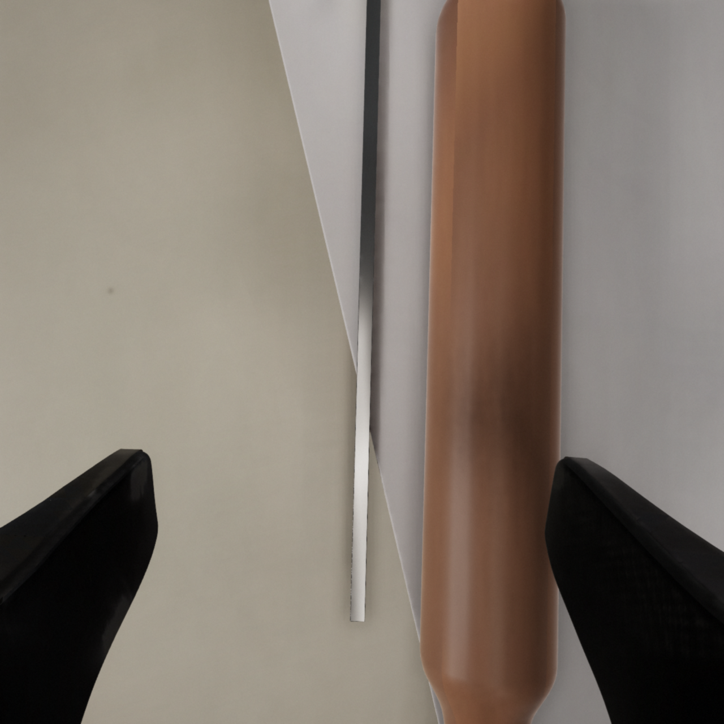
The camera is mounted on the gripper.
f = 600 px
Given the wooden rolling pin at <508, 485> and the skewer at <365, 292>, return the one farther from the camera. Tell me briefly.
Answer:
My answer is the skewer.
How much farther off is the point at <37, 8> than the point at <636, 716>? Tell me briefly.
Answer:
My estimate is 14.3 centimeters.
Find which of the point at <633, 668> and the point at <630, 373> lies farther from the camera. Tell me briefly.
Answer:
The point at <630, 373> is the more distant one.
